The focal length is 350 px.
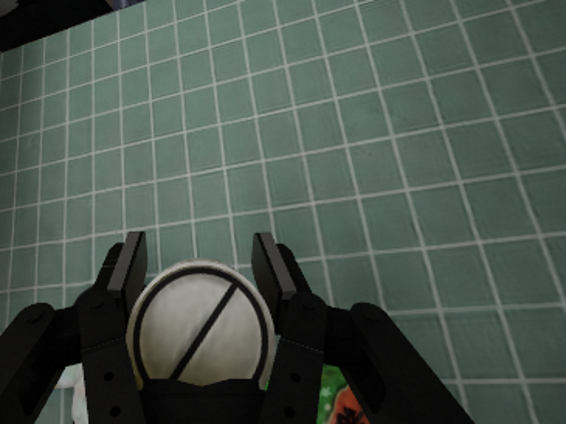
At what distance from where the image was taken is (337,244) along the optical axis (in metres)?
0.33

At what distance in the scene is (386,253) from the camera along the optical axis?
12.75 inches

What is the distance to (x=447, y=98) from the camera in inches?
13.18

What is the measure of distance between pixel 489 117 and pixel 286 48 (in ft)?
0.60

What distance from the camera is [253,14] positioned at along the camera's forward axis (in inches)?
14.18

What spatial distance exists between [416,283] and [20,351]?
0.29 meters

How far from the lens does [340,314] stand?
0.13 m

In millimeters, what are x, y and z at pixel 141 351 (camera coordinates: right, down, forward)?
(-52, 47, 119)

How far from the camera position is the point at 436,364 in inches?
12.33

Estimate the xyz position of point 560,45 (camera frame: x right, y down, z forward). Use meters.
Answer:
(0.210, -0.141, 0.333)

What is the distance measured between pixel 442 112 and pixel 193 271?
283 mm

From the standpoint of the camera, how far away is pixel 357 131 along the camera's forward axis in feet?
1.11

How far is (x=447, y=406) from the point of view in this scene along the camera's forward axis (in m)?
0.11

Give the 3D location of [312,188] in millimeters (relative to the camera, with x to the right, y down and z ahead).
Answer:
(17, -26, 334)

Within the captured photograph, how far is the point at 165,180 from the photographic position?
346 mm

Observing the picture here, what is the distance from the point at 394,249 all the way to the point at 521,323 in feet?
0.30

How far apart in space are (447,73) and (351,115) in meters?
0.09
